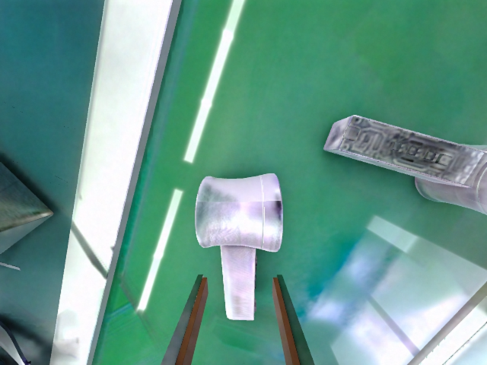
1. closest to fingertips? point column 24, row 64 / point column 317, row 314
Point column 317, row 314.
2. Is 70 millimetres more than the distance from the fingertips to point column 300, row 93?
Nope.
